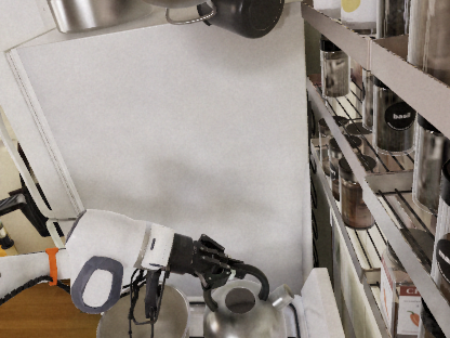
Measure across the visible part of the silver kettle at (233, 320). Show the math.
True span ≈ 18.1 cm
Opposite edges: (203, 317), (286, 328)
Span in the image = √((286 − 203)² + (328 − 317)²) = 84 px
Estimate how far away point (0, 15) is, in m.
1.572
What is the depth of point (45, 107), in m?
0.825
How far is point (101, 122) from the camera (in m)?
0.828
